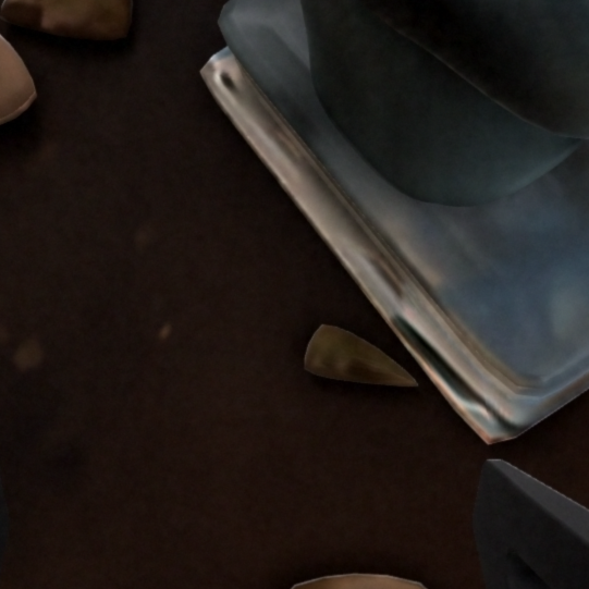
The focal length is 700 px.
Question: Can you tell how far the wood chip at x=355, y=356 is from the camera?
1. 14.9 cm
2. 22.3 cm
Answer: 2.

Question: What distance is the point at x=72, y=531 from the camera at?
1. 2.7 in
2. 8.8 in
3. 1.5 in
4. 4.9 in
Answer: 2.

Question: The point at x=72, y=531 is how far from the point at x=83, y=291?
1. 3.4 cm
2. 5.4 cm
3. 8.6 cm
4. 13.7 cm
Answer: 3.

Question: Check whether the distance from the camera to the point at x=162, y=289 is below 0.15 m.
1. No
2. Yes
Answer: 1.

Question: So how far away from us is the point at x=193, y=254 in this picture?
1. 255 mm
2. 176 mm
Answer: 1.

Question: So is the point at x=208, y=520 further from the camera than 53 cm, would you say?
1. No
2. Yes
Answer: 1.

